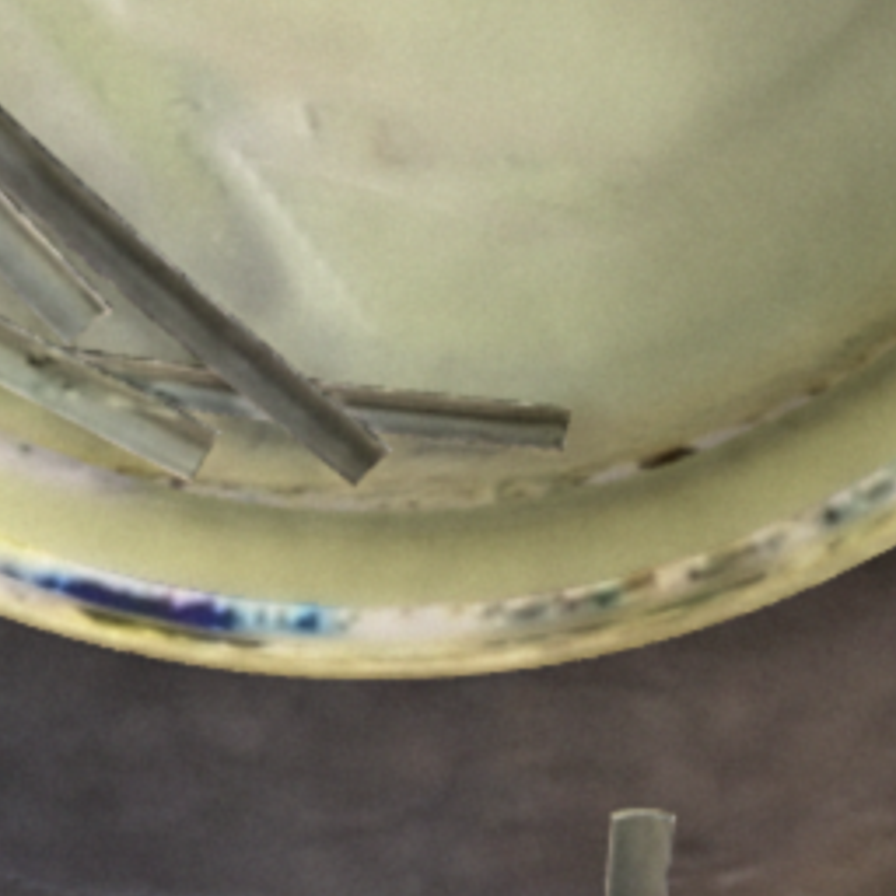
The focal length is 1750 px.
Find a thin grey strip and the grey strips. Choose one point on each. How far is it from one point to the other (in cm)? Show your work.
Thin grey strip: pixel (19, 355), depth ≈ 10.9 cm
Grey strips: pixel (512, 428), depth ≈ 11.2 cm
Offset across the image ≈ 3.1 cm
Depth offset = 11.2 - 10.9 = 0.3 cm
Total distance = √(offset across the image² + depth offset²) = √(3.1² + 0.3²) = 3.1 cm
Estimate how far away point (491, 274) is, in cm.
10.8
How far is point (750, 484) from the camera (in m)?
0.111
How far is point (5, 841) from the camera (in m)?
0.134
